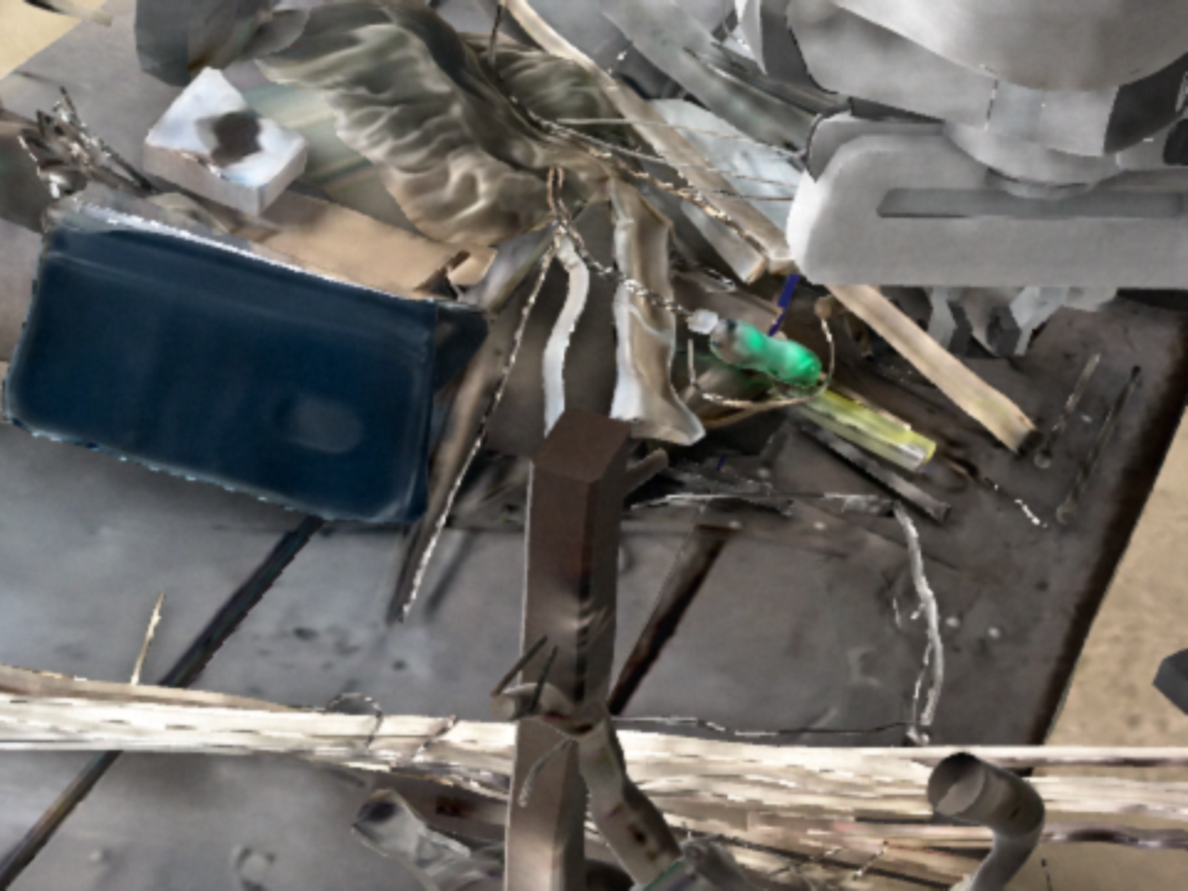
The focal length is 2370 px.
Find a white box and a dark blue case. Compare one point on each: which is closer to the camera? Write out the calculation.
White box: pixel (214, 154), depth ≈ 118.3 cm
Dark blue case: pixel (144, 337), depth ≈ 101.7 cm
Compare the depths: 101.7 < 118.3
Closer: dark blue case
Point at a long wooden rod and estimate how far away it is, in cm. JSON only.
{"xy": [1028, 439], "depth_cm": 106.5}
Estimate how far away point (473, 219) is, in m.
1.180
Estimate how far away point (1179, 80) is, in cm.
90.0
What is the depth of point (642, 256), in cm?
118.0
